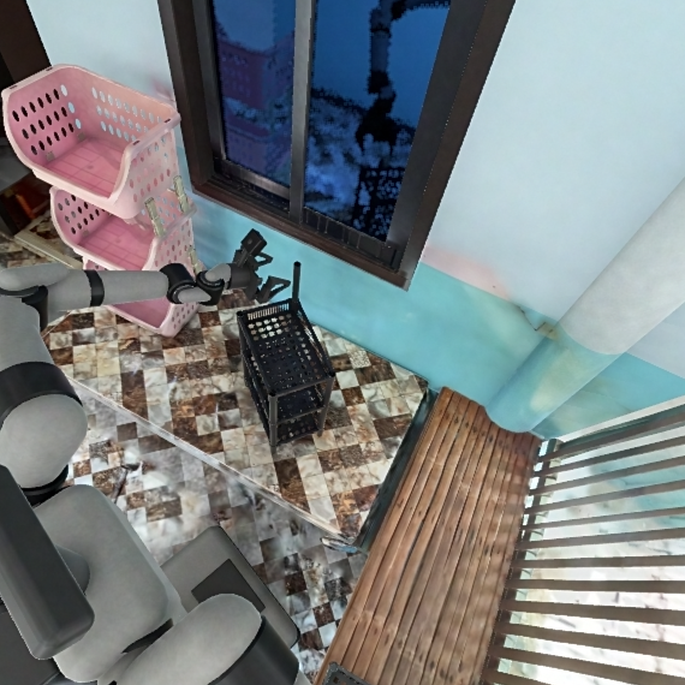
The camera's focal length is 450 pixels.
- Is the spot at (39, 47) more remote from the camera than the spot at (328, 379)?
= yep
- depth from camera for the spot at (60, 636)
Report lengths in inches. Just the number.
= 12.9
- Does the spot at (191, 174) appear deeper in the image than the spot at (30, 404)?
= yep
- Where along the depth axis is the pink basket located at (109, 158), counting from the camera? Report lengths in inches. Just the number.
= 46.9
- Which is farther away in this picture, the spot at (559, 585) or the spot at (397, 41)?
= spot at (559, 585)
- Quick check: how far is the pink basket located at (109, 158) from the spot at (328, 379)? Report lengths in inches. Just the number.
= 32.0
